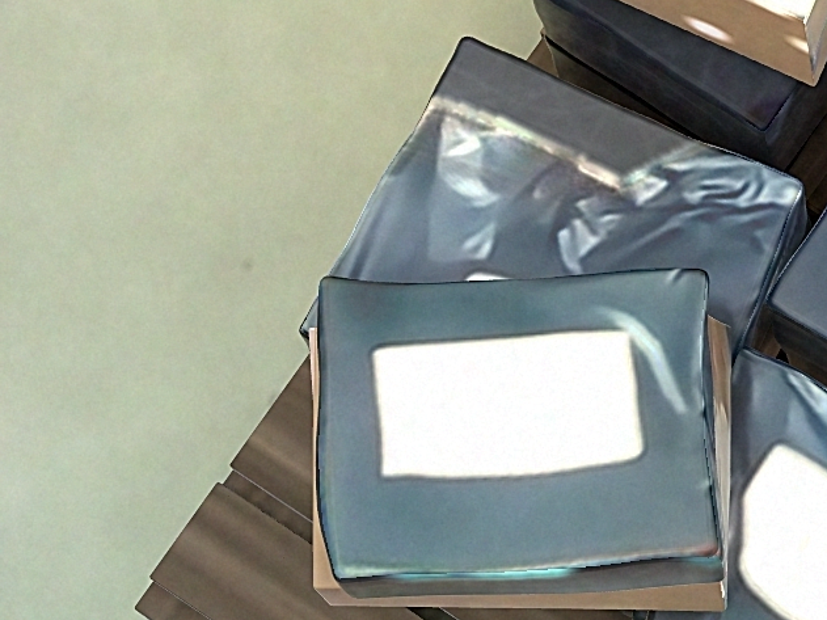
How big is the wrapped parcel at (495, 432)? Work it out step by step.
Real span ≈ 31.0 cm
Endpoints: (316, 437), (713, 428)
Apparent span = √((713 − 316)² + (437 − 428)²) = 397 px
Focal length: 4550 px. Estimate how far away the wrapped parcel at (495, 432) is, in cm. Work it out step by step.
Depth = focal length × real span / apparent span = 4550 × 31.0 / 397 = 355.3 cm
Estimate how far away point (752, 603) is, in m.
3.653
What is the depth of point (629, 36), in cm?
378.3
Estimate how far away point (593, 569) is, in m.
3.507
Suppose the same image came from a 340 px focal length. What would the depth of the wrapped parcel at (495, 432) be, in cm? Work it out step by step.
Depth = focal length × real span / apparent span = 340 × 31.0 / 397 = 26.5 cm
